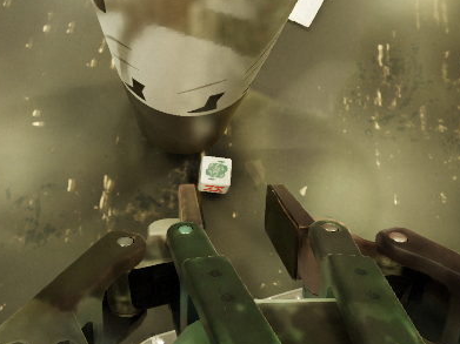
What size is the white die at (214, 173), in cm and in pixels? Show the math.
True size: about 2.0 cm
Endpoints: (213, 192), (216, 157)
Size in pixels = sqrt((216 - 213)^2 + (192 - 157)^2) = 35 px
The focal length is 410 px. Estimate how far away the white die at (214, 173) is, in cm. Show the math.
Depth = focal length * true size / size in pixels = 410 * 2.0 / 35 = 23.4 cm
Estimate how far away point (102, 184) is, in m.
0.24
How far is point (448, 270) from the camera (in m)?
0.11
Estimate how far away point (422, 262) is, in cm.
11.3
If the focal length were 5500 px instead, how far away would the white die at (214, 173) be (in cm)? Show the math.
Depth = focal length * true size / size in pixels = 5500 * 2.0 / 35 = 314.3 cm
